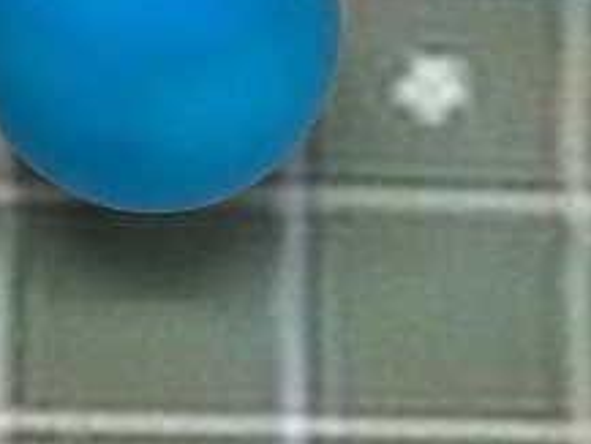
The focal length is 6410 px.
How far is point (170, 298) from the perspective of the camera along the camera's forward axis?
1.093 m

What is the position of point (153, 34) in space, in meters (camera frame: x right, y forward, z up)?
(-0.023, 1.056, 0.031)

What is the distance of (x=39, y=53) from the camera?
106.2 centimetres

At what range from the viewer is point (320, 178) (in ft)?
3.638

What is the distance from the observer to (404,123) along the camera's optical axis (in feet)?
3.662

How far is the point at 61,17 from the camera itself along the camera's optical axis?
1059 millimetres

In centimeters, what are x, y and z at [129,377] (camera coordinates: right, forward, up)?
(-2.8, 108.3, -2.6)

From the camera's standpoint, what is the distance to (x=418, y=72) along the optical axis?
1.123 meters

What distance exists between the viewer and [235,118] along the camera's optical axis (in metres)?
1.064

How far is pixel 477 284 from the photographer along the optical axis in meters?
1.096

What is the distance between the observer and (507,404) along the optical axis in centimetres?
108.1

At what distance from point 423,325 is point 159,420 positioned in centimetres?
4.9

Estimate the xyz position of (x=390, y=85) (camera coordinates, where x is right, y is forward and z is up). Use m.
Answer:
(0.017, 1.121, 0.024)
